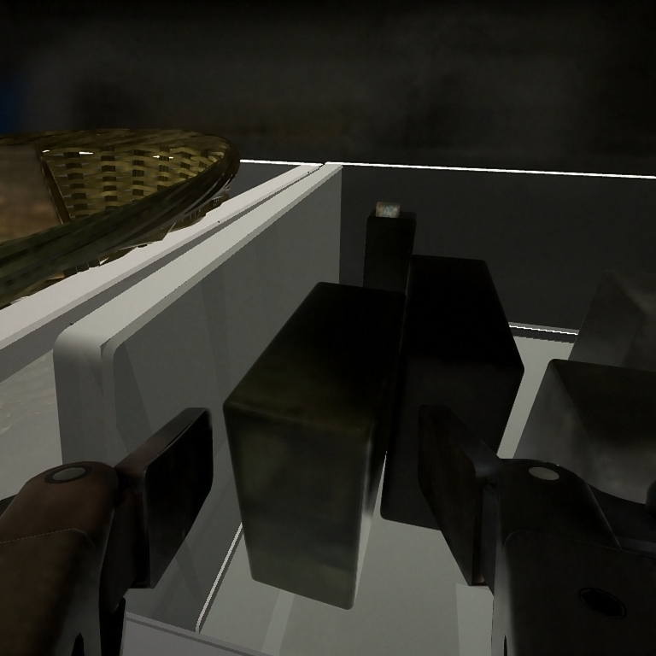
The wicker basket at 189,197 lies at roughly 0.13 m from the camera.
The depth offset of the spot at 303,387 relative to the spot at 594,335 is -0.12 m.
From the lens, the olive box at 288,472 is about 0.11 m away.
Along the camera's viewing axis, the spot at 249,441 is 0.11 m out.
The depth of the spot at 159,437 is 0.08 m.
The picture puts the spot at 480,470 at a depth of 0.06 m.
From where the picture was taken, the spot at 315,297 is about 0.17 m away.
